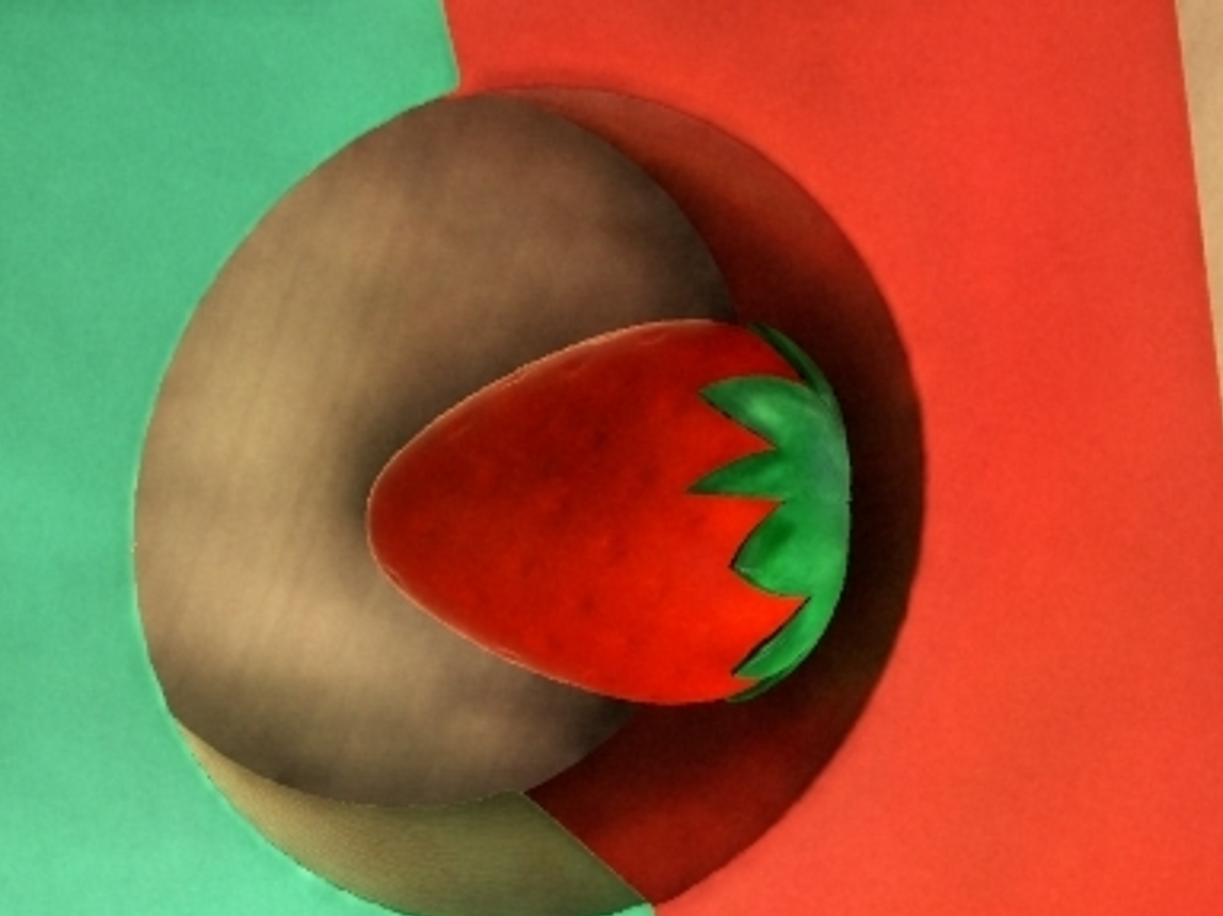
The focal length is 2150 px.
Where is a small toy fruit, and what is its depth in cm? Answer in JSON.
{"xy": [569, 525], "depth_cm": 20.2}
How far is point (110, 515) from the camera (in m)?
0.183
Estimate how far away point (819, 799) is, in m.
0.213
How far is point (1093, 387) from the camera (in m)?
0.211
